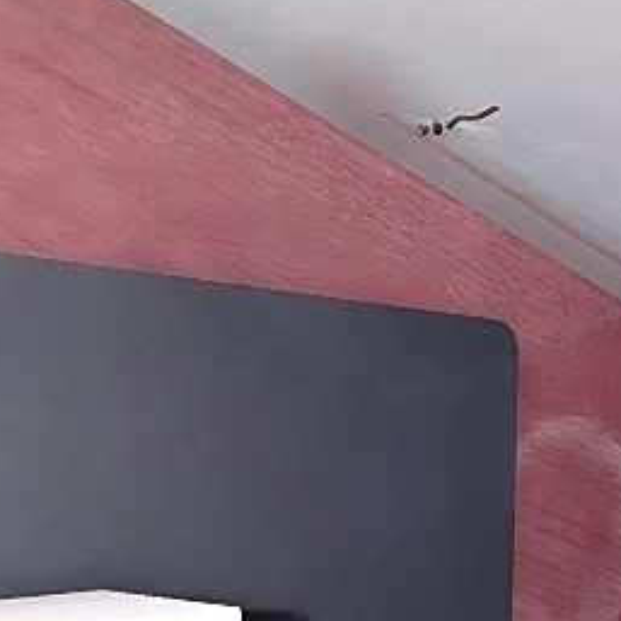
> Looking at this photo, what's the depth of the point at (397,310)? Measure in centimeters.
~39.7 centimeters
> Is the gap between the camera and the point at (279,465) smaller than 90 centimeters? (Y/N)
Y
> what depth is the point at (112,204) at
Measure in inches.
~13.6 inches
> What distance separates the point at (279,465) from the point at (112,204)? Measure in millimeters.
~85 millimeters
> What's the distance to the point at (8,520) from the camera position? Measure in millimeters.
~316 millimeters
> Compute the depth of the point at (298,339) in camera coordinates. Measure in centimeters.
~37.4 centimeters
